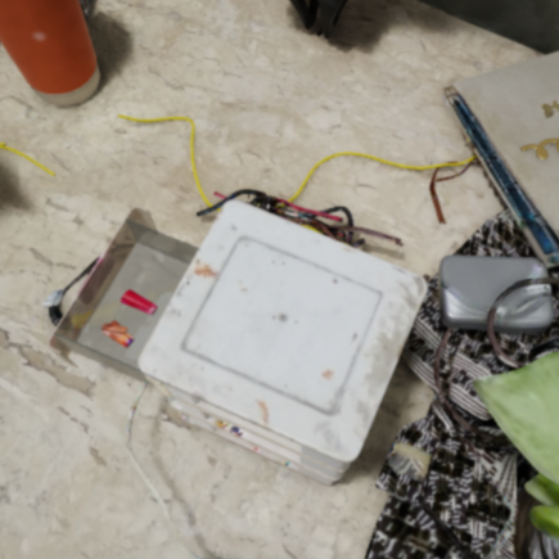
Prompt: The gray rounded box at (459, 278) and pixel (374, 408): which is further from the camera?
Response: gray rounded box at (459, 278)

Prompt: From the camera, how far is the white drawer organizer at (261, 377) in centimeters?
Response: 34.8

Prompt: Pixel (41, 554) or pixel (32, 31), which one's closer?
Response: pixel (41, 554)

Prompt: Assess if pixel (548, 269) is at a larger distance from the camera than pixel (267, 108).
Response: no

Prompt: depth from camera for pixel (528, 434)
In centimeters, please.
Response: 29.2

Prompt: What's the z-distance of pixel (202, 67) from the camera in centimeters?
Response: 64.1

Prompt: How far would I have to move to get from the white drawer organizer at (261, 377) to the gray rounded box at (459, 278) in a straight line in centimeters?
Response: 22.7

